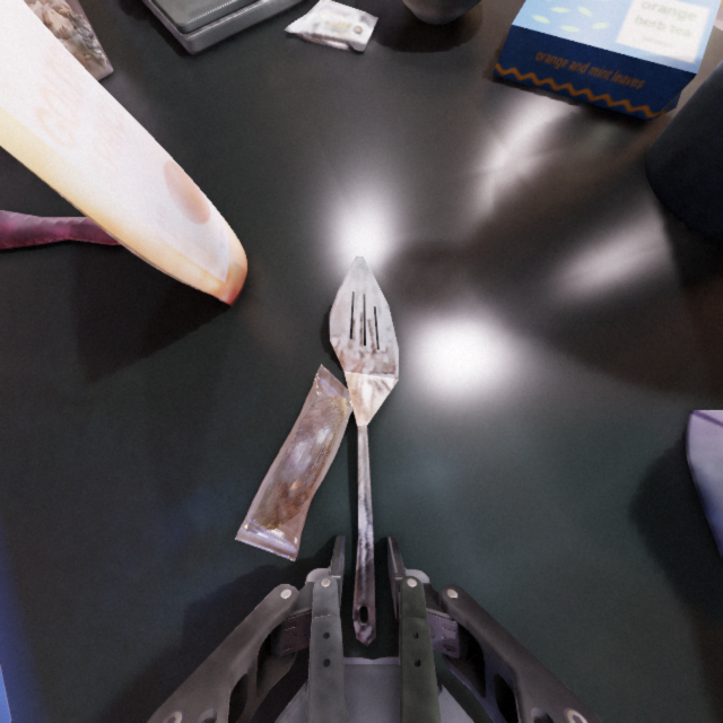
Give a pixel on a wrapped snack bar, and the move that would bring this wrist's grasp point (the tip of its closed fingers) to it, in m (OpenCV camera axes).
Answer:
(290, 497), offset (-0.051, -0.041, -0.005)

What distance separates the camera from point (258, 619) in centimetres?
9.7

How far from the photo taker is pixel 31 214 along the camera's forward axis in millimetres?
230

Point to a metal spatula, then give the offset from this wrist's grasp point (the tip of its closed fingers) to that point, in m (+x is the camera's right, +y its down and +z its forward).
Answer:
(363, 373), offset (-0.002, -0.123, 0.031)

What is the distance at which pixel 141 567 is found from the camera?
0.159 m

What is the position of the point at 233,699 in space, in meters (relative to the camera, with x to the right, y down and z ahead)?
(-0.048, 0.128, 0.086)

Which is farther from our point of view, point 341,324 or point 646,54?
point 646,54

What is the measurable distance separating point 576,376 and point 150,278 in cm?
39.0

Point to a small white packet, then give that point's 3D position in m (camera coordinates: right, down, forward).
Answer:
(349, 31), at (-0.015, -0.417, 0.287)

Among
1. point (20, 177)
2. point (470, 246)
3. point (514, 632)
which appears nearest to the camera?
point (514, 632)

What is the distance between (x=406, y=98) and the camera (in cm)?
26.9

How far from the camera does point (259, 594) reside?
0.155 metres

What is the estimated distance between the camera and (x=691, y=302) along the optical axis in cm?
20.7

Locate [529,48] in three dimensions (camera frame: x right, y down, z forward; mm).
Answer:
(185, -346, 251)

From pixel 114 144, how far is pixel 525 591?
355 mm

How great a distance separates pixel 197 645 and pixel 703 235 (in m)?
0.548

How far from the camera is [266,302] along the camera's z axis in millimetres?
207

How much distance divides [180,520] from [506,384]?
0.272 meters

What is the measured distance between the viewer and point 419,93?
272mm

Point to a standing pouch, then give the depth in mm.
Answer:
[130,202], 112 mm

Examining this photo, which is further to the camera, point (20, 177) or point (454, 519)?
point (20, 177)
